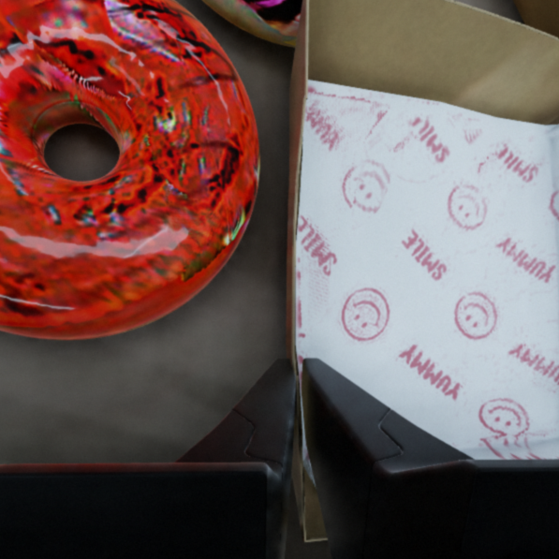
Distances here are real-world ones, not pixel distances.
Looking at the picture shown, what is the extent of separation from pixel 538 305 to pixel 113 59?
0.167 metres

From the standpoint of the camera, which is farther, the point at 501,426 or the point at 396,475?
the point at 501,426

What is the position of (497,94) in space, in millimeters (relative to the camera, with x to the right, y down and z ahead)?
(82, -70, 157)

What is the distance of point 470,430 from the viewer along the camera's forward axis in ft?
0.473

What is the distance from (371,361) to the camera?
137mm

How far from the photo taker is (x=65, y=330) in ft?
0.306

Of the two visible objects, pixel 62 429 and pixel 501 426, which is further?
pixel 501 426

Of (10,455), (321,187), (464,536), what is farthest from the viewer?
(321,187)

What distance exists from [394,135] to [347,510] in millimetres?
122

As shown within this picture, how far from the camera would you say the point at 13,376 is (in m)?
0.111

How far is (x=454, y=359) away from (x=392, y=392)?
1.13 inches

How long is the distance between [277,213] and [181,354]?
5.5 cm

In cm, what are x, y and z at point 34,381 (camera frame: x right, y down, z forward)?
(-6.6, 2.8, 11.2)

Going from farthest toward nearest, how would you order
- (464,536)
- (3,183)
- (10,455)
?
(10,455) → (3,183) → (464,536)

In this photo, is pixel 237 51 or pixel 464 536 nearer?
pixel 464 536

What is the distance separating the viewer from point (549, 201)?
168 mm

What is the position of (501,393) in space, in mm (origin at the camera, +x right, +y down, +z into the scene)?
(82, 42, 153)

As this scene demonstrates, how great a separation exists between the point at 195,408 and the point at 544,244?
0.147 m

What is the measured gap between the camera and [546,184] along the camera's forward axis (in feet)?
0.552

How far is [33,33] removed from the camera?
9.1cm

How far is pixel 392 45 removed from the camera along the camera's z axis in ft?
0.437

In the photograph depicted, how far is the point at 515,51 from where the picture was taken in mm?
143

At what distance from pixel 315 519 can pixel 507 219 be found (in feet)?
0.428
